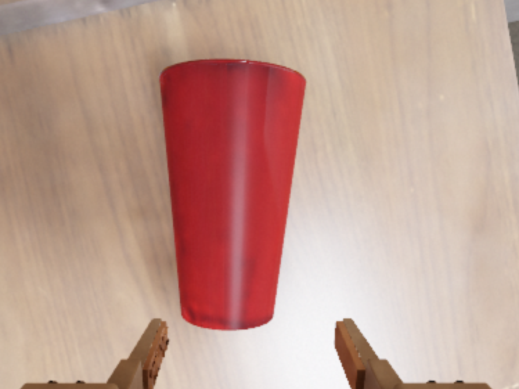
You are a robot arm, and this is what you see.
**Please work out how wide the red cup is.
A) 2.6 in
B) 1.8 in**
A

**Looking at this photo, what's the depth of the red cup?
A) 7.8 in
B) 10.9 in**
A

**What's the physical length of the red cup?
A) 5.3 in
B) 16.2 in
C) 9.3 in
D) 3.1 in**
A

